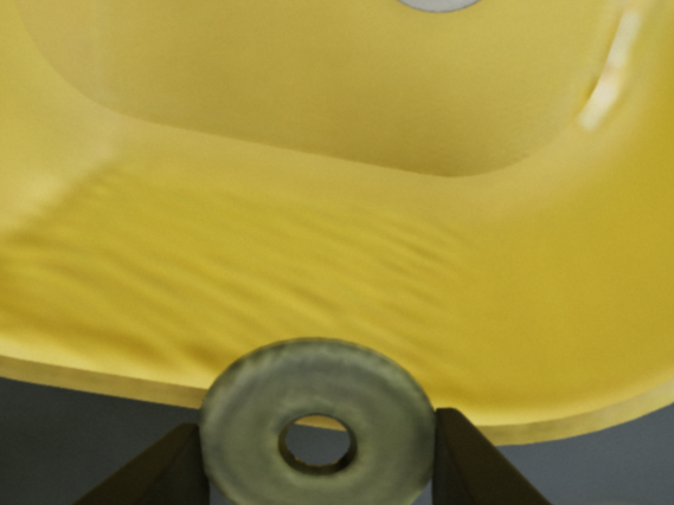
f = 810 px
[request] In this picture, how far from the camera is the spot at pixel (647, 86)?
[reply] Its depth is about 16.2 centimetres.
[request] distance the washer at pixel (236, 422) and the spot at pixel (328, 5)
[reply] Best guess: 9.2 centimetres.
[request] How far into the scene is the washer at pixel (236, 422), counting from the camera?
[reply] It's about 10.6 centimetres away.
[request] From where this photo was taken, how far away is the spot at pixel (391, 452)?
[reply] 10.7 centimetres, roughly.
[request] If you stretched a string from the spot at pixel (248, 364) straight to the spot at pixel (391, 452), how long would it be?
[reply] 2.3 centimetres
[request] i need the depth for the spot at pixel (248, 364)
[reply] 10.2 centimetres, roughly.
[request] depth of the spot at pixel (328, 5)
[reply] Roughly 16.2 centimetres from the viewpoint.
